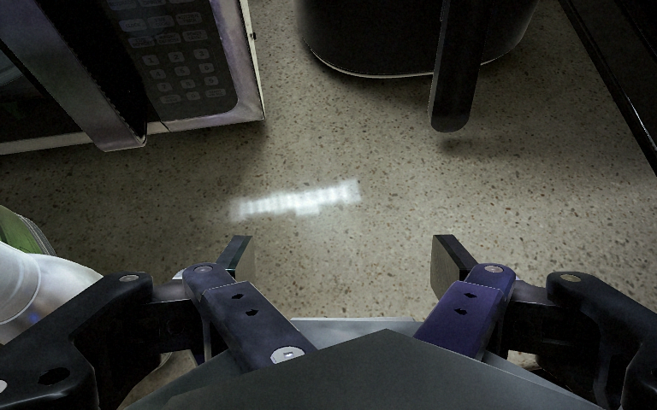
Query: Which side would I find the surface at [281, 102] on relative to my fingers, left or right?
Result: That's left.
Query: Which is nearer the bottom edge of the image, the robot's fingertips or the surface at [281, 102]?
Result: The robot's fingertips are nearer the bottom of the image than the surface at [281, 102].
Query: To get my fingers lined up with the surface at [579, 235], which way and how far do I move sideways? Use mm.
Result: Around 223mm right.
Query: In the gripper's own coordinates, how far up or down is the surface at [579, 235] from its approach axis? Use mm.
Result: Move 56mm down.
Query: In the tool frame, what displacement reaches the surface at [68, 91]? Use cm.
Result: It's 17.9cm left, 6.8cm up and 12.9cm forward.
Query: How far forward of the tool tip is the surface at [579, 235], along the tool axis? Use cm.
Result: 20.8cm or so.
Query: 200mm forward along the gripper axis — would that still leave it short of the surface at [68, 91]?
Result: No
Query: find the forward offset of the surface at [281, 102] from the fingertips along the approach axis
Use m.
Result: Around 0.304m to go.
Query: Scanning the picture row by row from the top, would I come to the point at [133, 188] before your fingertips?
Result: Yes.
